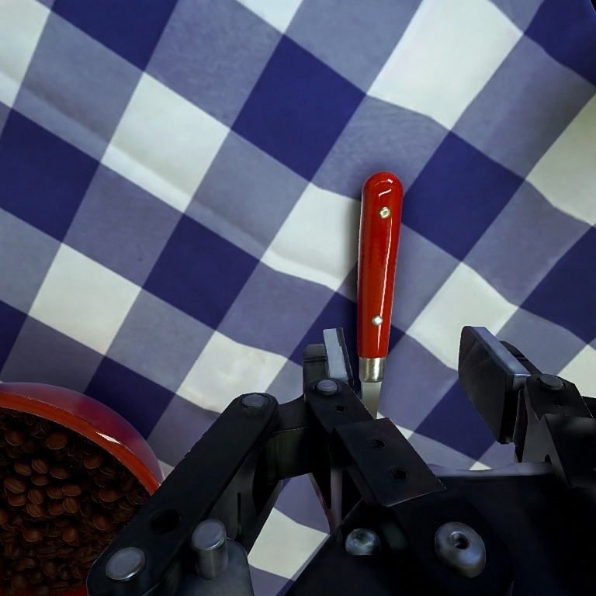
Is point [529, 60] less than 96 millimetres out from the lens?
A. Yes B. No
B
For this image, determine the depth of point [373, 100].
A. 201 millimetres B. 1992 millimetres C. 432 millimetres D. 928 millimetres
A
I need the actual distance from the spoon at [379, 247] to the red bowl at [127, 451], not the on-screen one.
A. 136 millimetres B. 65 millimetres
A
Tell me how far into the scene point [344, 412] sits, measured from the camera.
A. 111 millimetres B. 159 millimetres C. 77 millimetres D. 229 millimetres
A
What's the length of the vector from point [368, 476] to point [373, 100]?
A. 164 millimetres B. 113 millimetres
A
